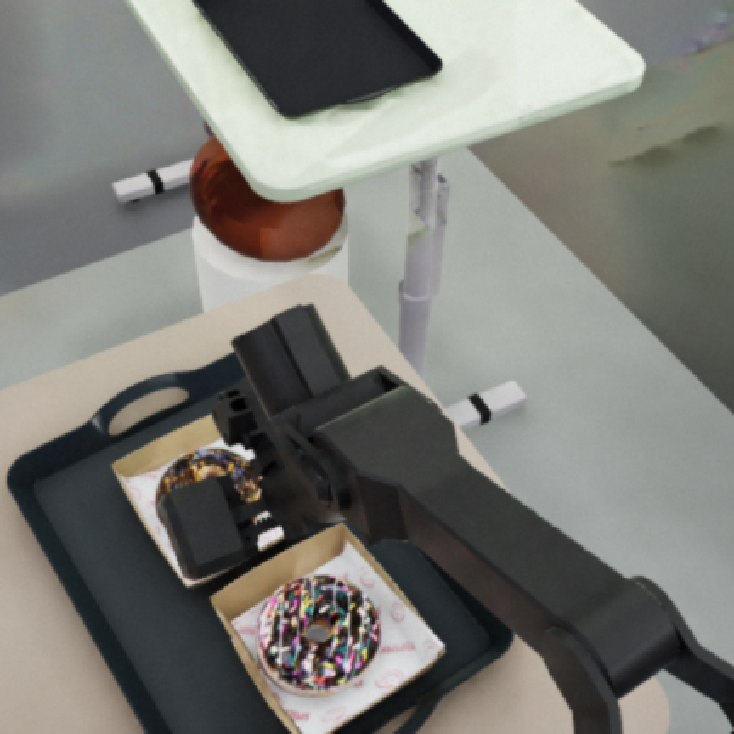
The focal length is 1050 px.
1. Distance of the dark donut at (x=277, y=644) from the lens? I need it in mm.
811 millimetres
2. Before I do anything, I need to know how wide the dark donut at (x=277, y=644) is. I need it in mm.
99 millimetres
